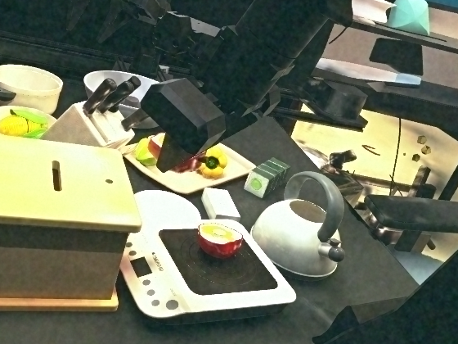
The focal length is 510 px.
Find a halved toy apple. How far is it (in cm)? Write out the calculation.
Location: (230, 241)
Edge pixels: (198, 232), (238, 248)
Span in the image = √((238 − 198)² + (248 − 232)²) = 43 px
Physical span ≈ 5.0 cm
Depth = focal length × physical span ÷ span in the image = 510 × 5.0 ÷ 43 = 59.3 cm
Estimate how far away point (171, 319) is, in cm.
49.9
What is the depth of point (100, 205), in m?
0.47
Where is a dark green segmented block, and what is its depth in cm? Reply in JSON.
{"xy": [256, 183], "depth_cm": 82.0}
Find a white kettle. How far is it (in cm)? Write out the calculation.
Location: (307, 253)
Edge pixels: (276, 202), (344, 258)
Span in the image = √((344 − 276)² + (258 − 202)²) = 88 px
Physical span ≈ 11.9 cm
Depth = focal length × physical span ÷ span in the image = 510 × 11.9 ÷ 88 = 69.0 cm
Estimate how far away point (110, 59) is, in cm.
124.8
